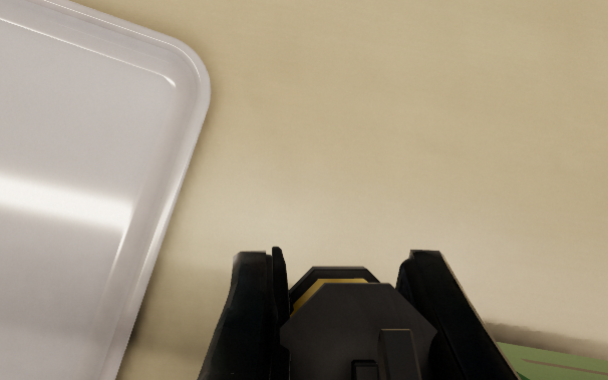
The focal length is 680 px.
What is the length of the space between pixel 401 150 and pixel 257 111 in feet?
0.282

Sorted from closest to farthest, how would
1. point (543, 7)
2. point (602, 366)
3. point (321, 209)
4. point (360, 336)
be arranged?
point (360, 336)
point (602, 366)
point (321, 209)
point (543, 7)

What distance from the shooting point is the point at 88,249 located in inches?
13.79

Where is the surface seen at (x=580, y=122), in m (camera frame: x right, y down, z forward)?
(0.165, -0.041, 0.414)

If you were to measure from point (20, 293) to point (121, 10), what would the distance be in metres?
0.159

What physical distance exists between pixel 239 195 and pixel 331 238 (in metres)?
0.057

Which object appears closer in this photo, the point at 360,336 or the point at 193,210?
the point at 360,336

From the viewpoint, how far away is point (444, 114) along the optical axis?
0.397 m

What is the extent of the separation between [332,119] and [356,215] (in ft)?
0.181

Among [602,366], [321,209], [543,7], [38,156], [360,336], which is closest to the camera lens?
[360,336]

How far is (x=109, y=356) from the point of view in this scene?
0.342 meters

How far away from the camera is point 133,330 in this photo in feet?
1.170

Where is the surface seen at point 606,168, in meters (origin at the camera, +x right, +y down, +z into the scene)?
(0.180, -0.013, 0.415)

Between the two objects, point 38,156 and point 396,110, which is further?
point 396,110

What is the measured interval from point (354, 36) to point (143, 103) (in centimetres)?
12.7

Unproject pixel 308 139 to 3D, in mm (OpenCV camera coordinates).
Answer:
(2, -28, 381)

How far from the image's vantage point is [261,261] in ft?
0.329

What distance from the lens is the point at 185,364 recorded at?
0.361 metres

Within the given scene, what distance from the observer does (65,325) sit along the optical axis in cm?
34.6

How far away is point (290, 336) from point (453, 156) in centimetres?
32.5

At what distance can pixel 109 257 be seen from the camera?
1.156ft

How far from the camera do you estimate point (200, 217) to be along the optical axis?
1.202 feet
